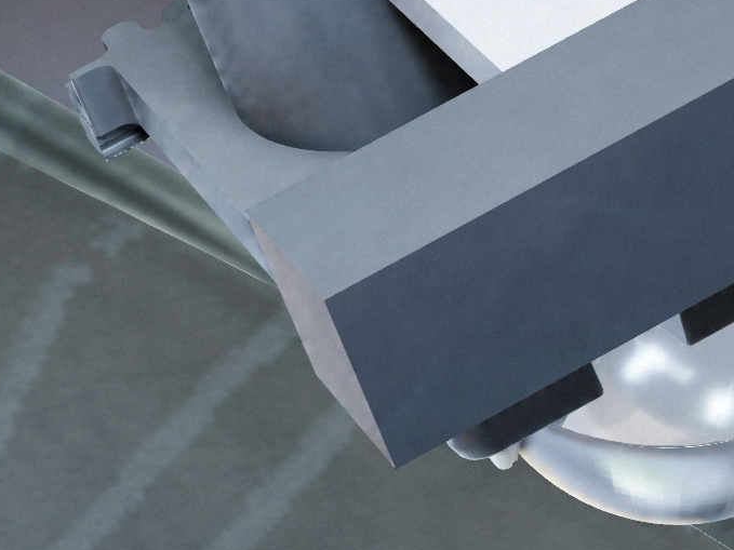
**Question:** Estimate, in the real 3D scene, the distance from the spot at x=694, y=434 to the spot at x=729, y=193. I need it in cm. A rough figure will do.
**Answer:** 20 centimetres

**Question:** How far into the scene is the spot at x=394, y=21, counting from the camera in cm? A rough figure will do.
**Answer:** 52 centimetres

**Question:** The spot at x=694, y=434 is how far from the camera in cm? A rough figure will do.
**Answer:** 66 centimetres

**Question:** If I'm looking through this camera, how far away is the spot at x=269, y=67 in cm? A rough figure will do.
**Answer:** 53 centimetres

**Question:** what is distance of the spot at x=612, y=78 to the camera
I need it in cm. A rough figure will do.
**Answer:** 46 centimetres

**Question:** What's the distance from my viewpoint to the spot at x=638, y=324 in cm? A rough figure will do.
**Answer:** 47 centimetres

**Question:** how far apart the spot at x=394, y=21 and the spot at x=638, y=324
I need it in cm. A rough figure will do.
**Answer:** 7 centimetres

